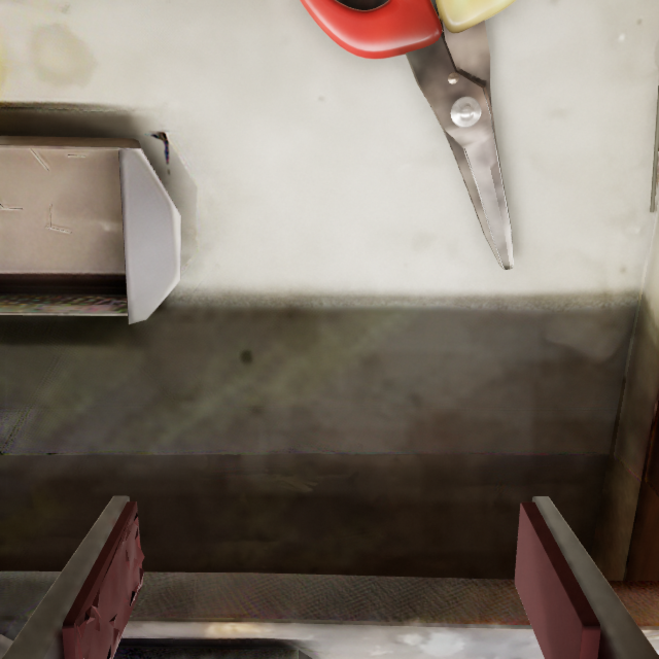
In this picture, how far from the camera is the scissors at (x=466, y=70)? 10.5 inches
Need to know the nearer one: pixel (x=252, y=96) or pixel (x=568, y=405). Pixel (x=252, y=96)
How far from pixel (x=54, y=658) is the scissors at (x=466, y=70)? 9.0 inches
